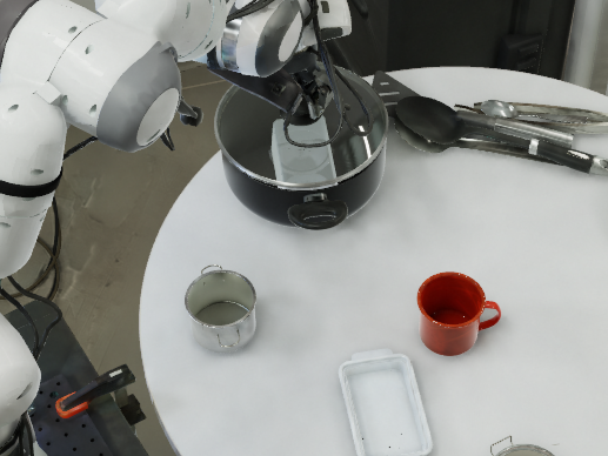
From this vantage point, how far off is the red mug seen at column 458, row 302 (centimetres)?
Answer:
217 centimetres
Depth order question: does point column 533, row 163 come after point column 295, row 51 going away from the camera?
Answer:
yes
In this image, is the white tray seen at column 389, row 436 over 400 centimetres away from the camera?
Answer:
no
How far apart are the red mug seen at column 458, row 302 and the white tray seen at column 389, row 436 in real space, point to point (centimetres)?
Answer:
22 centimetres
